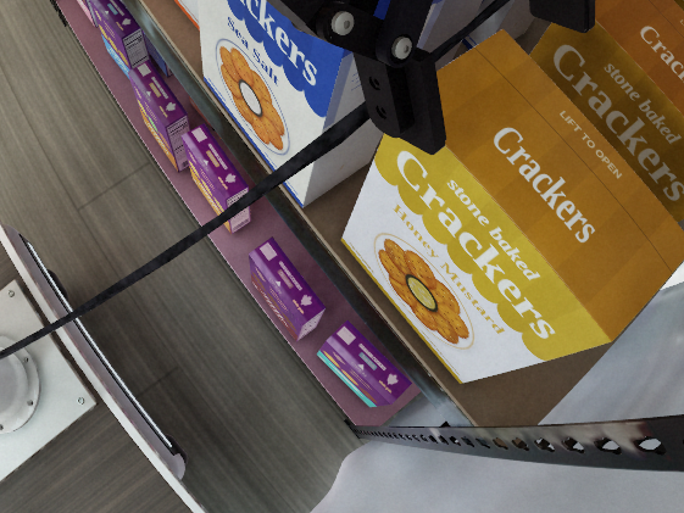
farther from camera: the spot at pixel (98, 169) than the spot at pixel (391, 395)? yes
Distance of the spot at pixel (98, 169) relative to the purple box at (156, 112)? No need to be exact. The distance is about 33 cm.
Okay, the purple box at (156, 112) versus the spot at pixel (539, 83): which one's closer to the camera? The spot at pixel (539, 83) is nearer.
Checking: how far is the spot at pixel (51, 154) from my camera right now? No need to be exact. About 119 cm from the camera.
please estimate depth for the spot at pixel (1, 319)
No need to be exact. Roughly 69 cm from the viewpoint.
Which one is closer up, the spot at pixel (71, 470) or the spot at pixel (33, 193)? The spot at pixel (71, 470) is closest.
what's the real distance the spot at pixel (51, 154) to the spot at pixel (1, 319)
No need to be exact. Around 61 cm.
